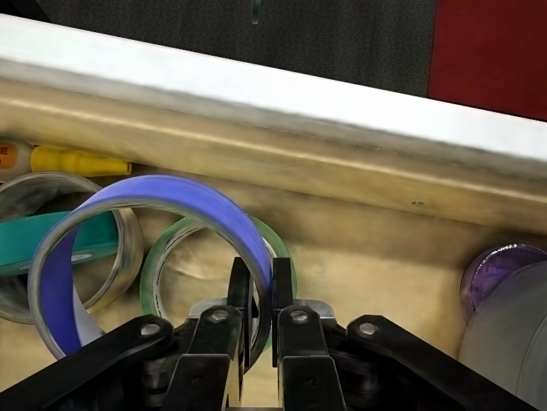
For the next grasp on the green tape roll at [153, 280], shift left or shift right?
left

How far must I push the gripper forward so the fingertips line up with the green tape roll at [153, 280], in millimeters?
67 mm

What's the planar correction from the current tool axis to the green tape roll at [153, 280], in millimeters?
left: 66 mm and down: 37 mm

